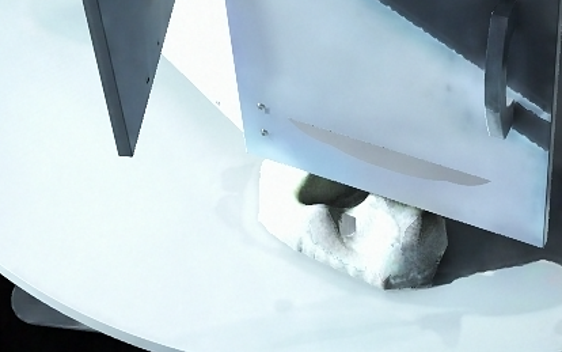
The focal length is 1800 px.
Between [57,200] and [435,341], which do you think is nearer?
[435,341]

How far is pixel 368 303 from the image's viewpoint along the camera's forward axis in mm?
1437

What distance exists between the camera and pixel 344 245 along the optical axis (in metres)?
1.455

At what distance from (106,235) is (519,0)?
0.466 metres

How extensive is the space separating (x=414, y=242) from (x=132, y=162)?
0.876 ft

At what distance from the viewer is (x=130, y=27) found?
1.053 metres

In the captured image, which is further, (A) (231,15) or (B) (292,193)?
(B) (292,193)

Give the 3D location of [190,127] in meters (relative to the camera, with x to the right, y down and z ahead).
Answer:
(-0.078, -0.042, 1.563)

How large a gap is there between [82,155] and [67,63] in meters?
0.110

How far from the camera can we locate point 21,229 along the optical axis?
1.509m

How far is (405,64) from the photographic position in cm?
128.3

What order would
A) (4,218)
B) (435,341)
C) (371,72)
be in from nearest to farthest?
(371,72)
(435,341)
(4,218)

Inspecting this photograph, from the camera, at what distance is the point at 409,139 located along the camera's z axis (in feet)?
4.424

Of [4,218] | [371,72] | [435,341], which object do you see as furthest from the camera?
[4,218]

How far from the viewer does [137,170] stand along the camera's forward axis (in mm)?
1538

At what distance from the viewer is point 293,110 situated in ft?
4.546

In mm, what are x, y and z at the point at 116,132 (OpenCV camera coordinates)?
(-98, -26, 1068)

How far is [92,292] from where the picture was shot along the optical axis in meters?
1.464

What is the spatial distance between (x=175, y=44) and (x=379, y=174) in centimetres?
21.5

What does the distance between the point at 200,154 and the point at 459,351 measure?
29.4 cm

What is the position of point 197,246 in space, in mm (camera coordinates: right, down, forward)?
(-69, 58, 1484)

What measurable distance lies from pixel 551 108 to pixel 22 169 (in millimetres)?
509

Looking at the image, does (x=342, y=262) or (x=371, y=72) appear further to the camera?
(x=342, y=262)
